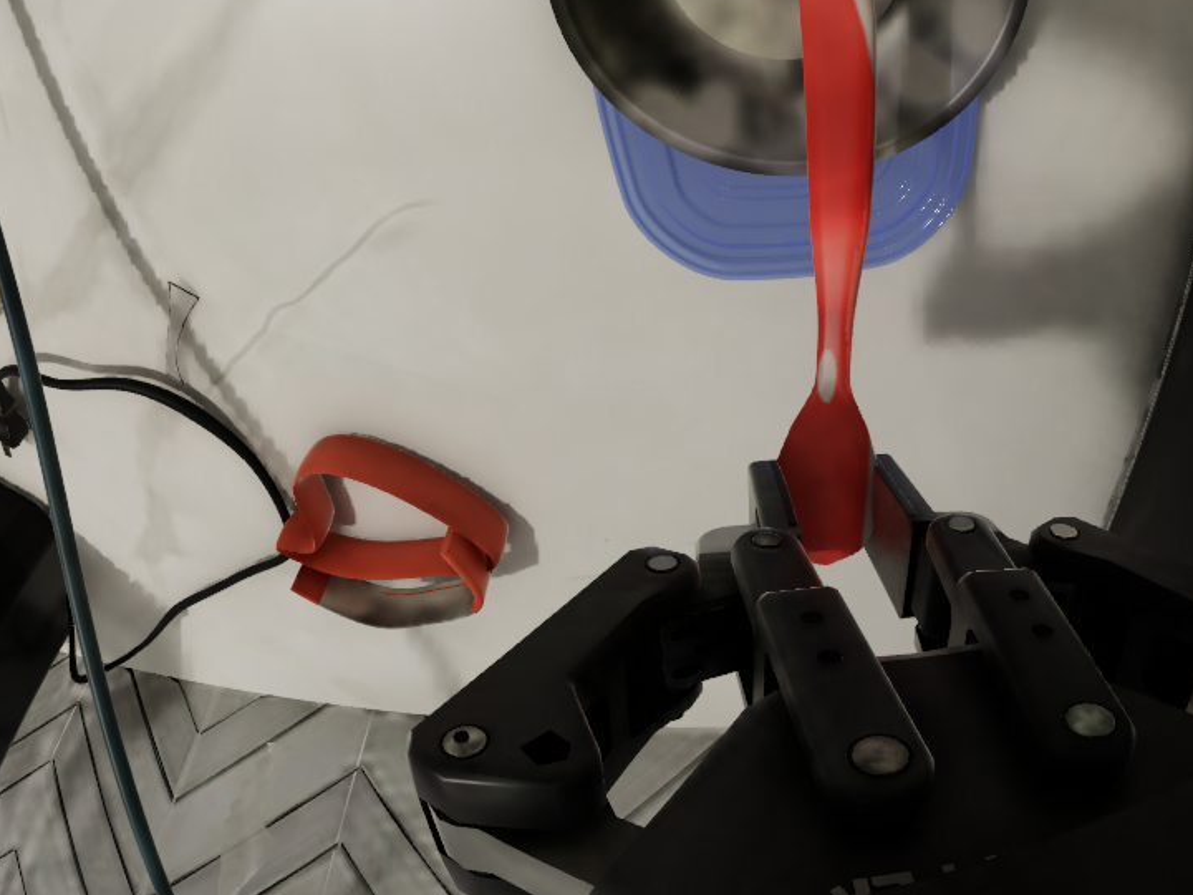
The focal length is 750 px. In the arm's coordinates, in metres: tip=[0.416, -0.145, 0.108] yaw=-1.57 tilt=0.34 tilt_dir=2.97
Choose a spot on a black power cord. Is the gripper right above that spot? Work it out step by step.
Black power cord: pixel (133, 387)
Spot straight below the gripper: (781, 274)
Error right in the picture ≈ -0.298 m
Error up in the picture ≈ -0.043 m
Picture right, in the arm's axes = (cos(yaw), sin(yaw)) = (cos(-1.57), sin(-1.57)) = (0.001, -1.000)
Picture up, in the arm's axes = (-sin(yaw), cos(yaw)) = (1.000, 0.001)
Move = error right * picture right + error up * picture up = -0.298 * (0.001, -1.000) + (-0.043) * (1.000, 0.001) = (-0.043, 0.298) m
Goal = tip + move = (0.416, -0.145) + (-0.043, 0.298) = (0.373, 0.153) m
Length of the move = sqrt((-0.043)^2 + 0.298^2) = 0.301 m
Lined up (within 0.02 m)? 0.301 >= 0.02, so no
